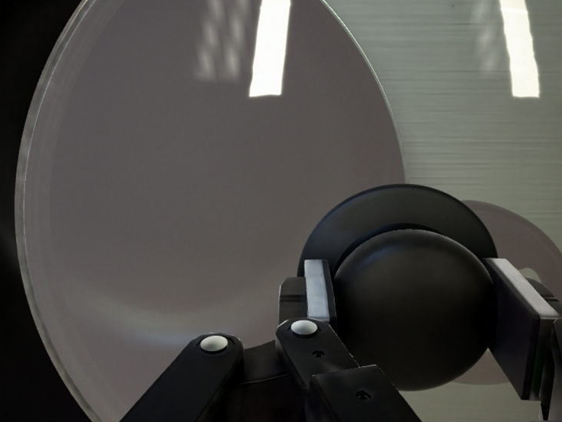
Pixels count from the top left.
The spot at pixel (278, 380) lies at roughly 11.4 centimeters from the camera.
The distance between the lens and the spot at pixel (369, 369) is 9.9 centimeters.
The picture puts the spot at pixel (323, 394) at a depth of 9.2 centimeters.
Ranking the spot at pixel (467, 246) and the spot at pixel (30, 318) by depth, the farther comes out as the spot at pixel (30, 318).
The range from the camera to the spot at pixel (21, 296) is 34.0 centimeters.
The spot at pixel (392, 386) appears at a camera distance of 9.4 centimeters.
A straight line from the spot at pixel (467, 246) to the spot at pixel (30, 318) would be 27.0 centimeters long.
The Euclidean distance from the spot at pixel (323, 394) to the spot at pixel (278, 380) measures 2.4 centimeters.
